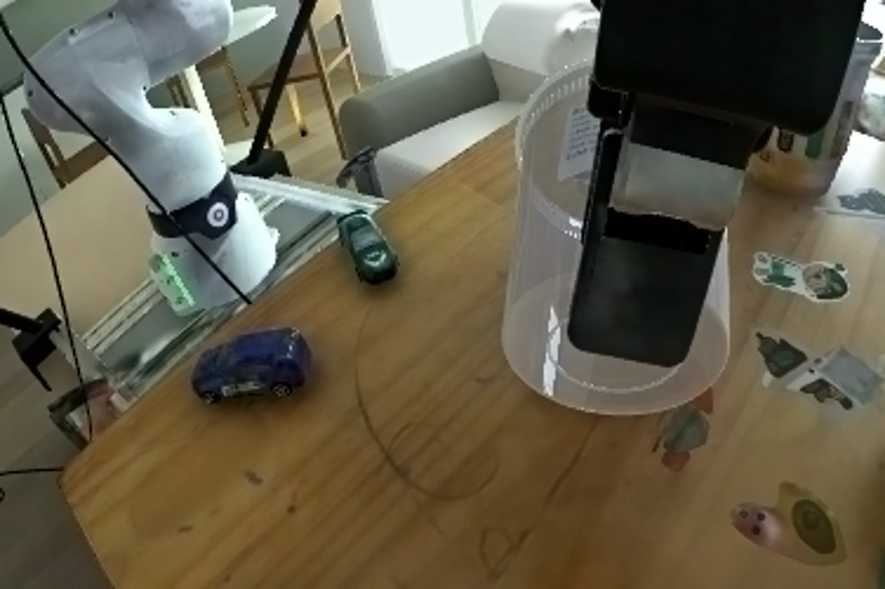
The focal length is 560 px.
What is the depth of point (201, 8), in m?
0.468
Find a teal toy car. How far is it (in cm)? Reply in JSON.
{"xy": [354, 236], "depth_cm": 32.3}
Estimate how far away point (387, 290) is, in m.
0.316
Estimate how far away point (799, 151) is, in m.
0.311
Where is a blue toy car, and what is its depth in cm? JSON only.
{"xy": [220, 373], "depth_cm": 25.9}
